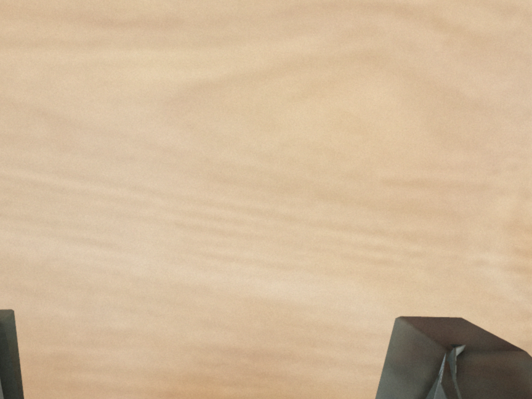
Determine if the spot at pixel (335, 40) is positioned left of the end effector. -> no
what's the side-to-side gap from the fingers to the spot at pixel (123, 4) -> From here, 2.6 centimeters left.
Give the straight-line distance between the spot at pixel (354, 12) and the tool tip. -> Distance is 15.6 centimeters.
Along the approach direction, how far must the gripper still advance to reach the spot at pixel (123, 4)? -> 15.3 centimeters forward.
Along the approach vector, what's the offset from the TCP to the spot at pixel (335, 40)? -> It's 15.1 centimeters.
